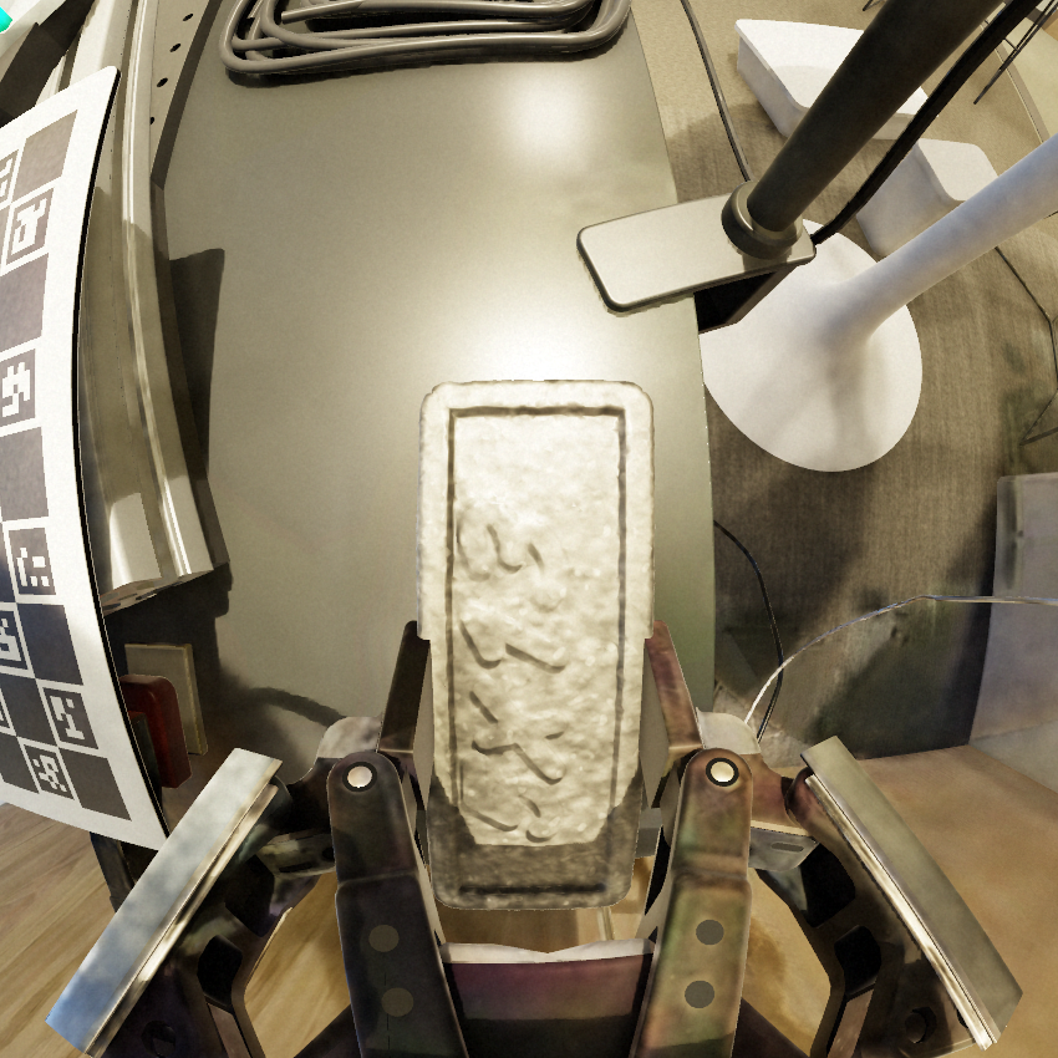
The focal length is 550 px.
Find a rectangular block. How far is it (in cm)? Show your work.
Position in the image: (519, 595)
Edge pixels: (430, 644), (643, 644)
Apparent span = 643 - 430 = 213 px
Real span ≈ 4.5 cm
Distance = focal length * real span / apparent span = 550 * 4.5 / 213 = 11.6 cm
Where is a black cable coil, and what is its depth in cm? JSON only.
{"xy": [344, 57], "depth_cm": 12.7}
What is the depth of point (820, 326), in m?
0.766
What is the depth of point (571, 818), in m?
0.118
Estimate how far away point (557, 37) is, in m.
0.124
